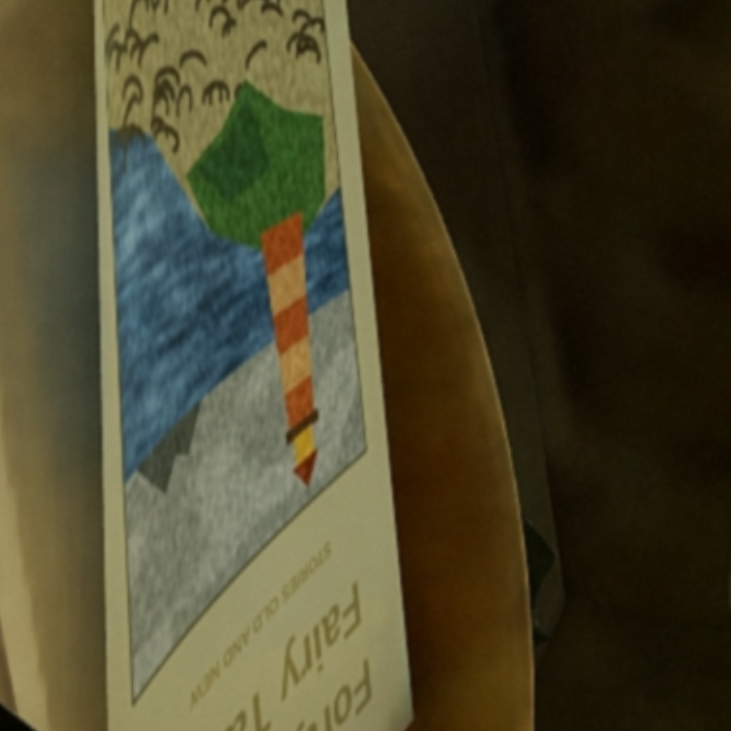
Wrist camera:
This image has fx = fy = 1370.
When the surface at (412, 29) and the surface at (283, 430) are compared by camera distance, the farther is the surface at (412, 29).
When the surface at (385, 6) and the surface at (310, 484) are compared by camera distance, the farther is the surface at (385, 6).
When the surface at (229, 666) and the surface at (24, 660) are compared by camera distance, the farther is the surface at (229, 666).
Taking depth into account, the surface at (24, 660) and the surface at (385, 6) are 53 cm apart.
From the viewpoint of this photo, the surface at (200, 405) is 23 cm away.
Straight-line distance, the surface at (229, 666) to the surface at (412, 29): 51 cm.
